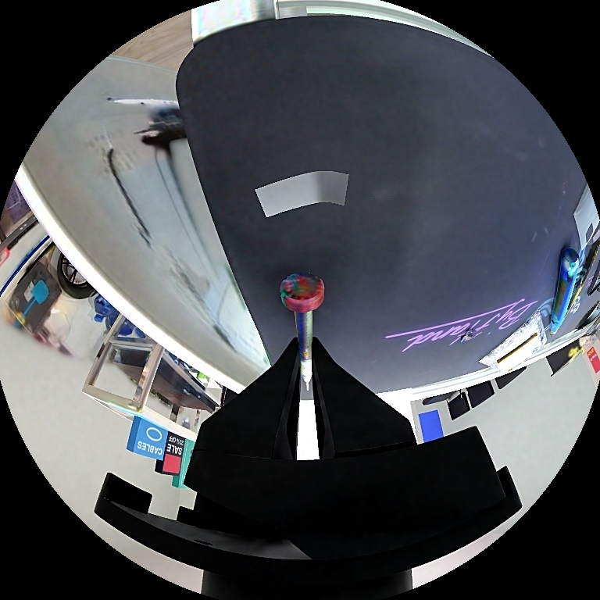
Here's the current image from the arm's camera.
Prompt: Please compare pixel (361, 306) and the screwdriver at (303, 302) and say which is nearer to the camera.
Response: the screwdriver at (303, 302)

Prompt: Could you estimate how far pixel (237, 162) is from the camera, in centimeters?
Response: 6.5 centimeters

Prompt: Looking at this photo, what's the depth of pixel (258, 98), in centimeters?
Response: 4.9 centimeters

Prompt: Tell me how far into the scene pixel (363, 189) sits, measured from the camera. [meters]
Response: 0.073 meters

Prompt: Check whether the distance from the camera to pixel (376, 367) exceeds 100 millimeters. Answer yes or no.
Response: yes

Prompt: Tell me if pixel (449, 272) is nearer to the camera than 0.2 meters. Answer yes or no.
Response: yes

